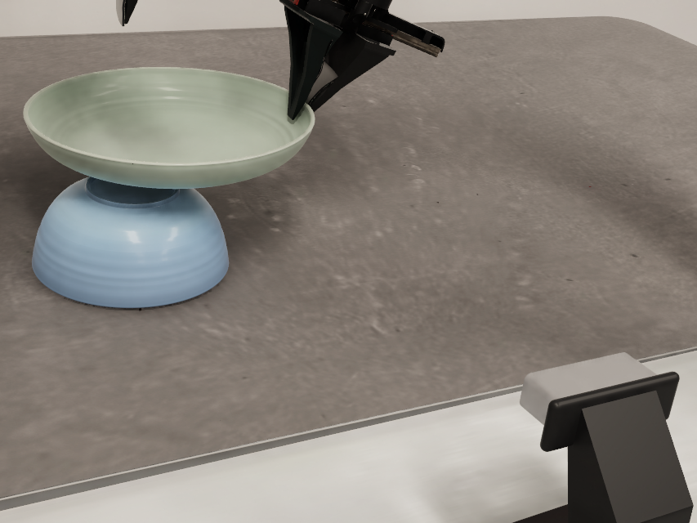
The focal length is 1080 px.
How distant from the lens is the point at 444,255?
0.820 m

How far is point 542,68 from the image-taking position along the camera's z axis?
4.246ft

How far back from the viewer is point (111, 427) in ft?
1.941

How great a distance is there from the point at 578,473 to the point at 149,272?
1.121 ft

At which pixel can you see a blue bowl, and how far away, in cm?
(100, 230), 69.8 cm

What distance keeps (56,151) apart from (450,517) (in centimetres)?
33.9

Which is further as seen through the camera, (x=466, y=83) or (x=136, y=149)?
(x=466, y=83)

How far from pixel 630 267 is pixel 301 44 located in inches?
11.95

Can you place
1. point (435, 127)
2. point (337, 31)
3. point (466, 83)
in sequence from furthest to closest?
point (466, 83) → point (435, 127) → point (337, 31)

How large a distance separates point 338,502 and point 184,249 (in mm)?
232

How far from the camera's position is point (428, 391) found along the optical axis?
654 millimetres

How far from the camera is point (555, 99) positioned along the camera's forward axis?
1.192 m

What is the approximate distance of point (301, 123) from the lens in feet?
2.558

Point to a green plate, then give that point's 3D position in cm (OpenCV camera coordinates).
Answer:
(87, 113), at (-19.2, -10.9, 79.7)

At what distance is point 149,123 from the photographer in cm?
79.3

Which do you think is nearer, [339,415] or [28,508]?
[28,508]

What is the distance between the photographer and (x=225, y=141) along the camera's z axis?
30.39 inches

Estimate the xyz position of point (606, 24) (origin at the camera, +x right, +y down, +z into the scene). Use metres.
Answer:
(0.363, -0.333, 1.519)

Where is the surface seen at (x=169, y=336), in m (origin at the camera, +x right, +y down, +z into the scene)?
(-0.112, 0.047, 0.680)
